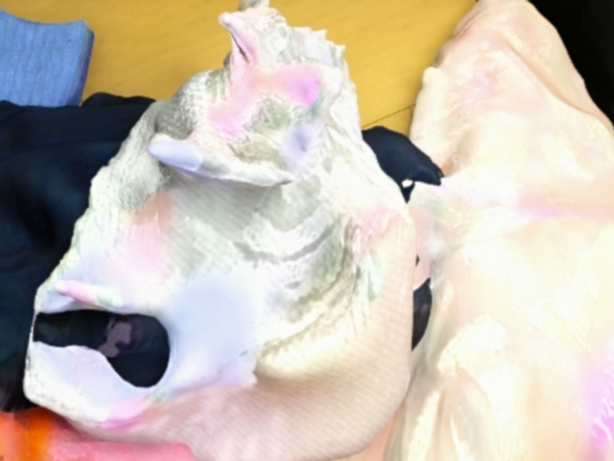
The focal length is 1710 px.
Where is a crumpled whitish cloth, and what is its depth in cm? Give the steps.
Position in the image: (289, 263)
Opposite edges: (172, 442), (349, 79)
Apparent size = √((349 − 172)² + (442 − 79)²) = 404 px
Actual size ≈ 22.1 cm
Distance from the camera = focal length × actual size ÷ apparent size = 1710 × 22.1 ÷ 404 = 93.5 cm
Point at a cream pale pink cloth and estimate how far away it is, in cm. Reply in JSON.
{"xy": [559, 397], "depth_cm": 88.1}
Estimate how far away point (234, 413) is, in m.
0.910
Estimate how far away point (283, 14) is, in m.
1.044
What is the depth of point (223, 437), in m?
0.919
